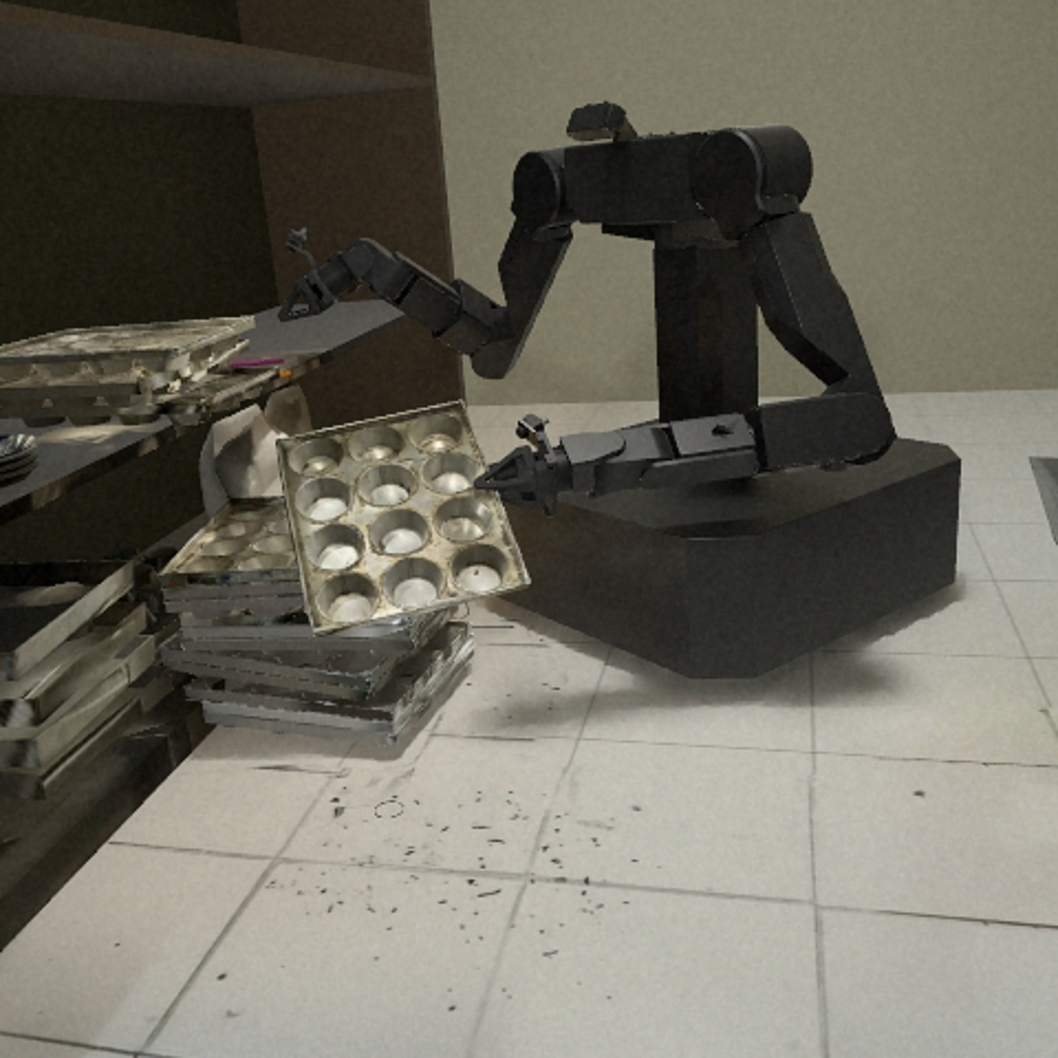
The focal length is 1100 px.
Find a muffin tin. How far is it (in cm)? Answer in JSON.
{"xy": [212, 706], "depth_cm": 156.1}
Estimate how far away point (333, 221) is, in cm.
276.2
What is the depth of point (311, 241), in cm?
279.4
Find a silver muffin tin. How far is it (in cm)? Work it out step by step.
Location: (406, 543)
Opposite edges: (291, 540), (497, 492)
Span in the image = sqrt((497 - 291)^2 + (540 - 492)^2) = 212 px
Real span: about 26.9 cm
Distance from the camera = focal length * real span / span in the image = 1100 * 26.9 / 212 = 139.6 cm
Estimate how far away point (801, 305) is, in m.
1.42
